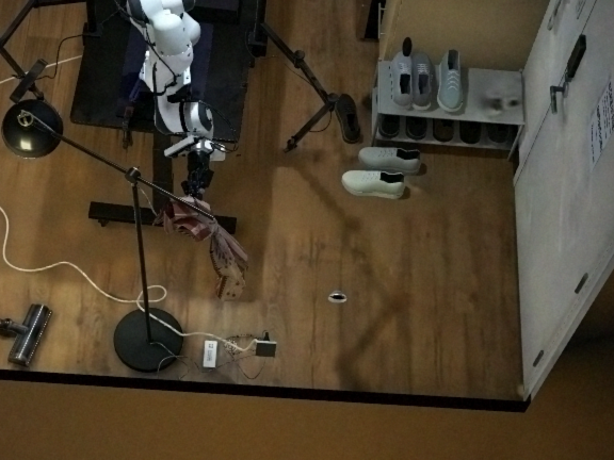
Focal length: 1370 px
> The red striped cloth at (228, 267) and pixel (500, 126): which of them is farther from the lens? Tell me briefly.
I think pixel (500, 126).
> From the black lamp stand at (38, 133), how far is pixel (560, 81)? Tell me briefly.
It's about 6.5 feet.
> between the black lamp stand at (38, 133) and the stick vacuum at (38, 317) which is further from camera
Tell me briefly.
the stick vacuum
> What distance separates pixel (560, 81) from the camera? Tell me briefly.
Its depth is about 17.1 feet.
